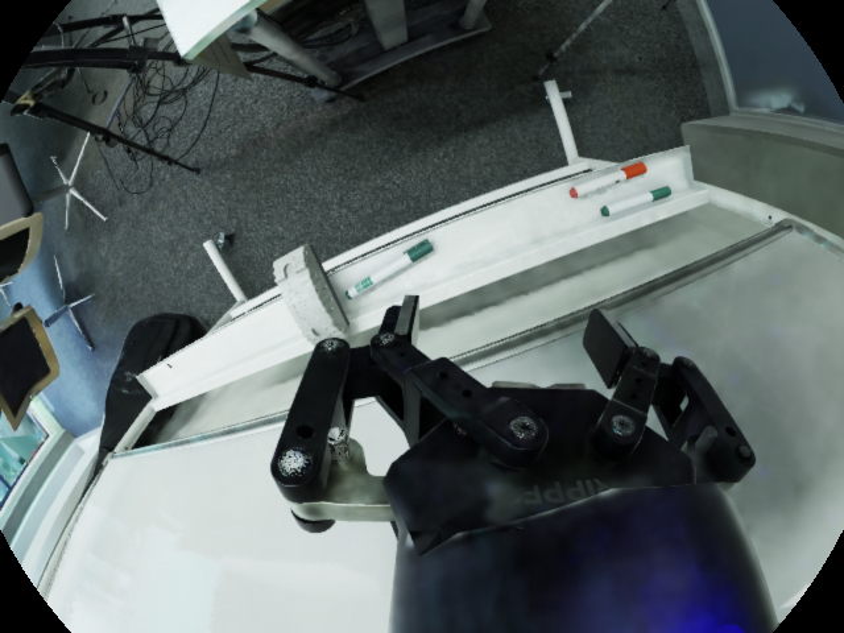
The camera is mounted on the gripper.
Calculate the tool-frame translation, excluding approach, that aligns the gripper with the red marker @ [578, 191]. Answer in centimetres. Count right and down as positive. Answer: 15.2, -4.2
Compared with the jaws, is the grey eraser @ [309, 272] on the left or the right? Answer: left
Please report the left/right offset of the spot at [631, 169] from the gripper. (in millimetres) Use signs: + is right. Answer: 239
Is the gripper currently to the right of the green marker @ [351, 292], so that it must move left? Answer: yes
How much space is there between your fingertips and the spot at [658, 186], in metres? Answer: 0.448
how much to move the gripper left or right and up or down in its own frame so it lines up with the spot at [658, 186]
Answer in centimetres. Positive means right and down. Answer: 31.0, -7.1
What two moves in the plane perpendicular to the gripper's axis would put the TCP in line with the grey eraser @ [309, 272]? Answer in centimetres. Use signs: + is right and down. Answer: -20.4, 6.5
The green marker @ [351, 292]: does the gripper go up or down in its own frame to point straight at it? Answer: down
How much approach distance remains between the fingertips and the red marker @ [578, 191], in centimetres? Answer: 28.6
